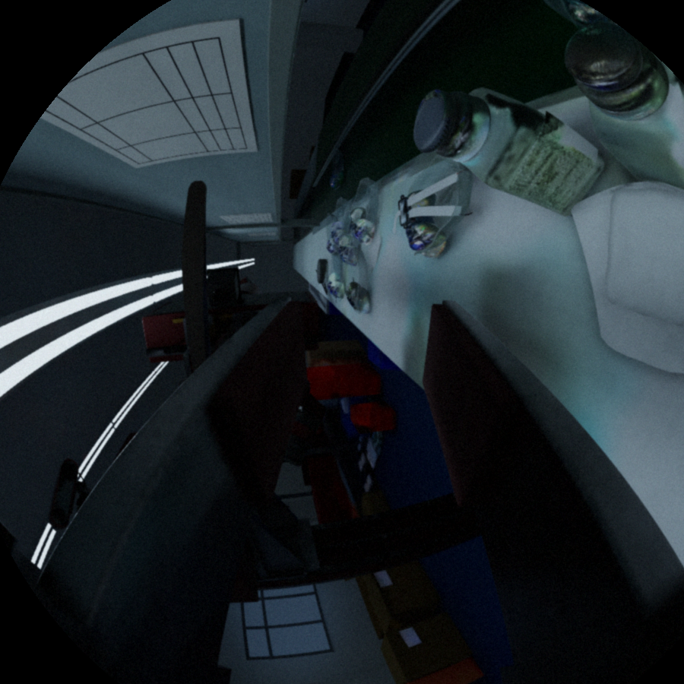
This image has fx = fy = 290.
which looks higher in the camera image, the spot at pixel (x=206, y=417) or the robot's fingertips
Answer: the robot's fingertips
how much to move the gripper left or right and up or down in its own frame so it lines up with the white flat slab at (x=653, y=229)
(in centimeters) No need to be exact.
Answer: 17 right, then 5 up
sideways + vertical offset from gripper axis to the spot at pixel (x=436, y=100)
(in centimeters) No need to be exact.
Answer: 4 right, then 10 up
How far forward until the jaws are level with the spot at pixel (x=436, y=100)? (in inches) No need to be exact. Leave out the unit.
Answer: 3
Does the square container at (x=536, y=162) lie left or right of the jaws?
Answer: right
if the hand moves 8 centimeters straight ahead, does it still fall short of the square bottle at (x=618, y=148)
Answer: no
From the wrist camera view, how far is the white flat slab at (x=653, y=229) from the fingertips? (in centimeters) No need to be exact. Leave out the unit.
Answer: 18
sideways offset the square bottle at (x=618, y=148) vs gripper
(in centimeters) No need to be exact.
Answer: 12 right
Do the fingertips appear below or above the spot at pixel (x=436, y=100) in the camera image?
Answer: below
